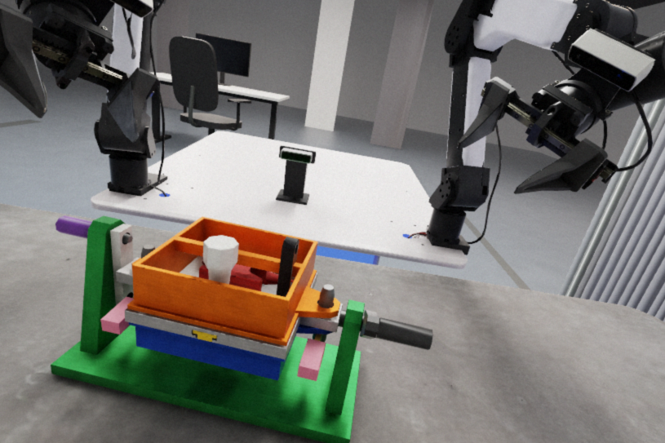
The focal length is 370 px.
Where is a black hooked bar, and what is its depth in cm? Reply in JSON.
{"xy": [285, 272], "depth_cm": 29.3}
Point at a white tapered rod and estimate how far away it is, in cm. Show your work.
Position in the image: (224, 258)
Opposite edges: (203, 257), (237, 260)
Span in pixels = √((237 − 203)² + (260 − 257)²) = 34 px
Real span ≈ 2.3 cm
Distance from the camera = focal length × real span / span in pixels = 370 × 2.3 / 34 = 25.0 cm
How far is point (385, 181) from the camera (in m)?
1.048
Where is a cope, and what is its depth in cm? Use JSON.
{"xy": [245, 314], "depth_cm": 26.0}
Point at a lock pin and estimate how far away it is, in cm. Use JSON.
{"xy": [72, 222], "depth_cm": 31.0}
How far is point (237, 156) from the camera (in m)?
1.020
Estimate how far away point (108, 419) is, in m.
0.279
